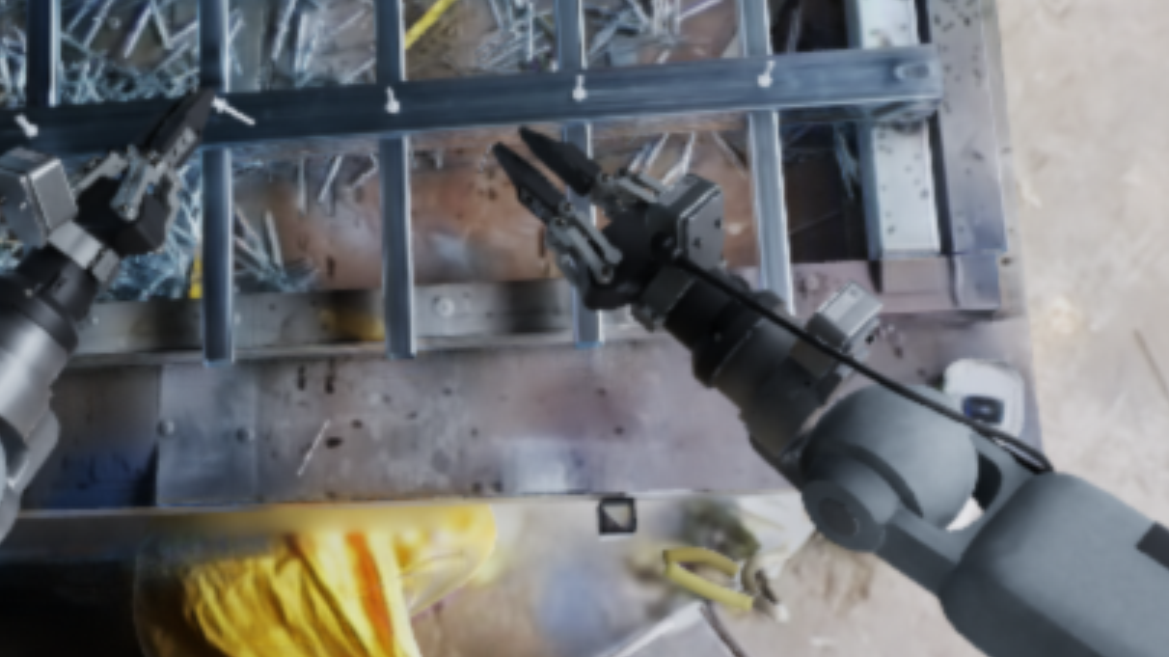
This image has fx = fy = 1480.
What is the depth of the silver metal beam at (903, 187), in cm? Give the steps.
True size ≈ 4.9 cm
Edge pixels: (862, 192), (934, 185)
Size in the image = sqrt((934 - 862)^2 + (192 - 185)^2) = 72 px
Depth = focal length * true size / size in the image = 1480 * 4.9 / 72 = 100.7 cm
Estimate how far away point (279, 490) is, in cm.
107.0
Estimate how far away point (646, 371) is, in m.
1.065
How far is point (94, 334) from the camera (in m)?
1.061
